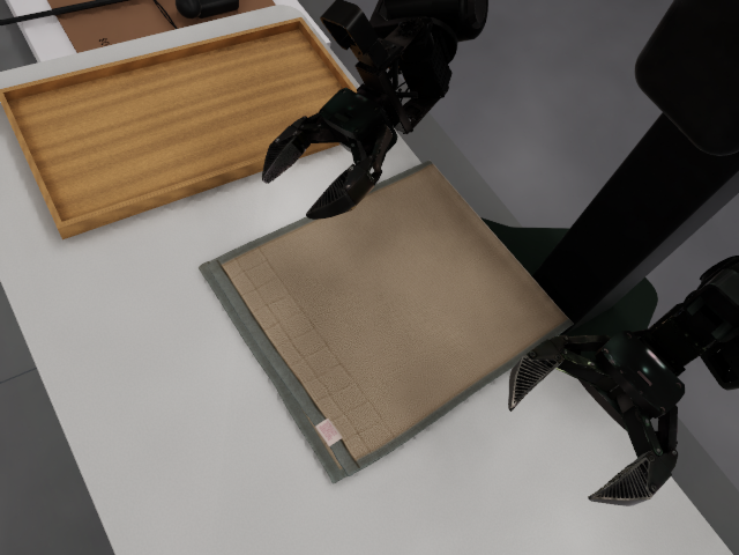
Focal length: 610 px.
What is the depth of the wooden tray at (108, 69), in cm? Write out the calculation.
Physical size ≈ 46.9 cm
Edges: (4, 95), (298, 22)
Size in the image = √((298 − 4)² + (95 − 22)²) = 303 px
Distance = focal length × physical size / size in the image = 610 × 46.9 / 303 = 94.4 cm
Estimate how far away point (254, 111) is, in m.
0.949
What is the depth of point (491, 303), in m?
0.851
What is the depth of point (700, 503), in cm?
159.3
